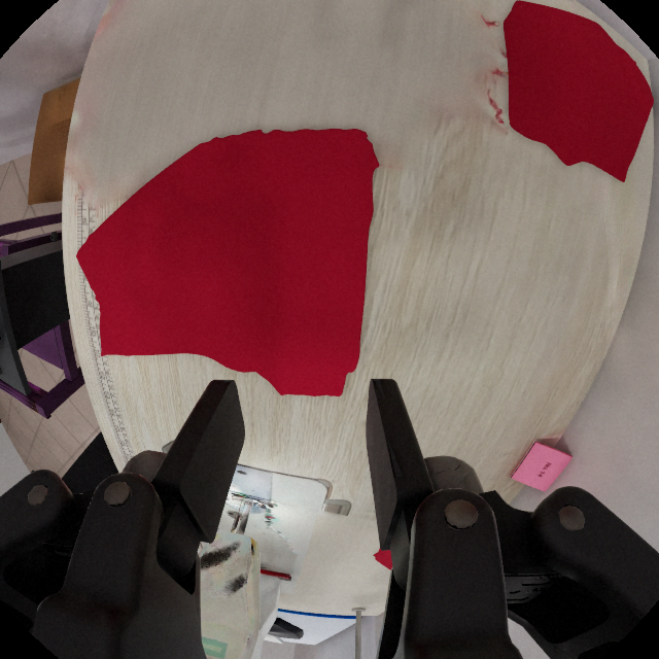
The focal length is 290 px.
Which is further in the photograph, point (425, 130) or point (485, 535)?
point (425, 130)

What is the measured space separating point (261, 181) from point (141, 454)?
0.169 m

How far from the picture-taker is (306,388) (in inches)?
8.88

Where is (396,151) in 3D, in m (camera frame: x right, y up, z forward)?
(0.042, 0.111, 0.158)

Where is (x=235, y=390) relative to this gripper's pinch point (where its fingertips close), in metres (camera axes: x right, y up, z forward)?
(-0.018, 0.005, -0.005)

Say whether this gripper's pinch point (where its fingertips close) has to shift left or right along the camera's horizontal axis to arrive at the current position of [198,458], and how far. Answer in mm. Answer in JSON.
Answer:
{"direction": "left", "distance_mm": 18}

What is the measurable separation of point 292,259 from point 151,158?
0.442ft

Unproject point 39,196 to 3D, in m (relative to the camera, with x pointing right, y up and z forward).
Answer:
(-0.615, 0.283, 0.357)

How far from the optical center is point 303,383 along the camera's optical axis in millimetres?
224

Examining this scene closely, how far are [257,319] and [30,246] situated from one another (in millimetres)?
769

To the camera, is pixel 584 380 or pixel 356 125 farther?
pixel 584 380

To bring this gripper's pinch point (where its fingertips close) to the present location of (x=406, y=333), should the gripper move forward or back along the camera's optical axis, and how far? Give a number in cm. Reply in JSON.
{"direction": "forward", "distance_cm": 12.6}

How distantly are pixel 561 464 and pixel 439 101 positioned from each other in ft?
1.175

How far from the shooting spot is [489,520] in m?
0.031

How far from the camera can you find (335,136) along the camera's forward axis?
154 mm

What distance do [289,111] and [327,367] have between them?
0.593 feet

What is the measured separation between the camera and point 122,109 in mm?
143

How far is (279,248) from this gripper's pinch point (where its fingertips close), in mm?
131

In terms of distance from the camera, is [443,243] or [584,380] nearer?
[443,243]

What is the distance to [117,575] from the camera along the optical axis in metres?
0.020

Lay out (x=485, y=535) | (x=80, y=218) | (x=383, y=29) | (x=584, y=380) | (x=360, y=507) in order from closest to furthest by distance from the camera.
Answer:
(x=485, y=535) < (x=383, y=29) < (x=80, y=218) < (x=584, y=380) < (x=360, y=507)

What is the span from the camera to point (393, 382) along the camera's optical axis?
0.070 meters

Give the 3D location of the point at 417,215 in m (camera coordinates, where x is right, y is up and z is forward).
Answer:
(0.056, 0.073, 0.173)

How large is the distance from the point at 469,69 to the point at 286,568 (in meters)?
0.669

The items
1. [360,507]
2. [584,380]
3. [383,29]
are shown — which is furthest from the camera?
[360,507]

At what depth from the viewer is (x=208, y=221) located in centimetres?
17.8

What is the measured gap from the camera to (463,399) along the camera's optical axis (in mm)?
226
